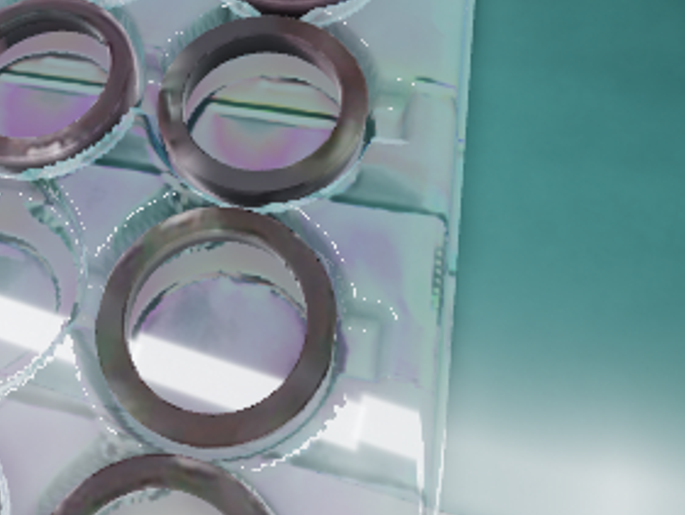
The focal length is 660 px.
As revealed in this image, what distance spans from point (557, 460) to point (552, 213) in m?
0.060

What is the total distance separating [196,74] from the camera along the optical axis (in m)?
0.177

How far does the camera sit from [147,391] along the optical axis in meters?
0.145

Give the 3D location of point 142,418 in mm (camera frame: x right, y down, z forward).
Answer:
(-45, 35, 143)

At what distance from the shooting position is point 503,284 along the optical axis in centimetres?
17.4

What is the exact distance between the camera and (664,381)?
0.555 ft

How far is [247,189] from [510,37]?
0.094 metres

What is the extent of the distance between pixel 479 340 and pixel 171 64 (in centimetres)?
10.7

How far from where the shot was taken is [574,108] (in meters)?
0.193

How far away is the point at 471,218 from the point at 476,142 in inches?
0.89

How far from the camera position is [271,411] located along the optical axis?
14.6 centimetres

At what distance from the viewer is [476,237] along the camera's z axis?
0.178m

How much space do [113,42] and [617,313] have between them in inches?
5.85

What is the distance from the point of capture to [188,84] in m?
0.175

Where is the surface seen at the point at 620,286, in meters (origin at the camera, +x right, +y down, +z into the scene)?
(0.065, 0.006, 0.176)

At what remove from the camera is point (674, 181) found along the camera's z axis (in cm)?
18.7

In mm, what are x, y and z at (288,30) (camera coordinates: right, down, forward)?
(-16, -64, 180)
